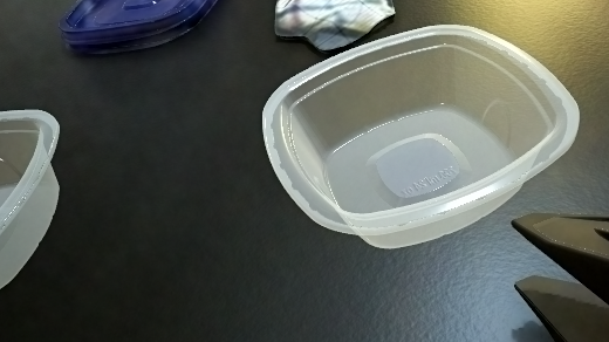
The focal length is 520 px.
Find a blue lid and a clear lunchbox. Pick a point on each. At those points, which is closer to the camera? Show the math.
Blue lid: pixel (145, 8), depth ≈ 61.5 cm
Clear lunchbox: pixel (370, 145), depth ≈ 39.0 cm
Compare the depths: 39.0 < 61.5
Closer: clear lunchbox
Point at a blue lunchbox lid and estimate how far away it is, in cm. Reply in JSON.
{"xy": [175, 31], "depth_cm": 57.7}
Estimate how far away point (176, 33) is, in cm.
57.8
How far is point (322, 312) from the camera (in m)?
0.298
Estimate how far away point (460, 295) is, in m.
0.290
